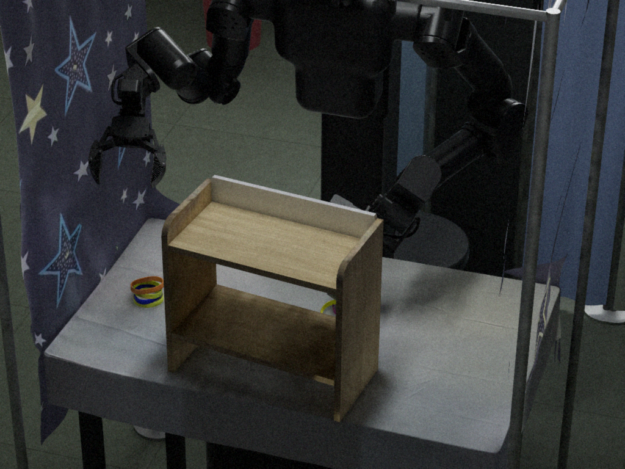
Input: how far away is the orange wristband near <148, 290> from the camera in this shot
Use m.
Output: approx. 3.76m
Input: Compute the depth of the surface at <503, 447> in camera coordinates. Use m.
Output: approx. 3.39m
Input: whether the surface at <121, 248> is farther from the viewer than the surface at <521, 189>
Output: no
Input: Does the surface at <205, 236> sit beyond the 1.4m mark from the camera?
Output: yes
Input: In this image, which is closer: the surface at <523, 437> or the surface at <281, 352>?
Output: the surface at <281, 352>
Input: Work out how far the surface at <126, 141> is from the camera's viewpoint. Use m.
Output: approx. 3.56m
